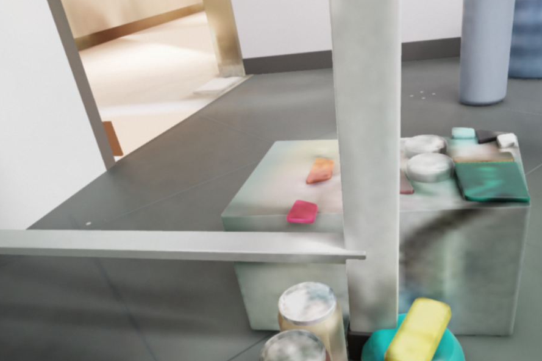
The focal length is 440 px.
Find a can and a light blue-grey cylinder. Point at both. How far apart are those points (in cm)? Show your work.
Can: pixel (297, 356), depth ≈ 36.0 cm
Light blue-grey cylinder: pixel (491, 12), depth ≈ 103.7 cm
Offset across the image ≈ 74.9 cm
Depth offset = 103.7 − 36.0 = 67.7 cm
Distance = √(offset across the image² + depth offset²) = √(74.9² + 67.7²) = 101.0 cm
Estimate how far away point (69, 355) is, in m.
0.564
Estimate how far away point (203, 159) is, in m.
1.102
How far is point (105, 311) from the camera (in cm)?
63.1
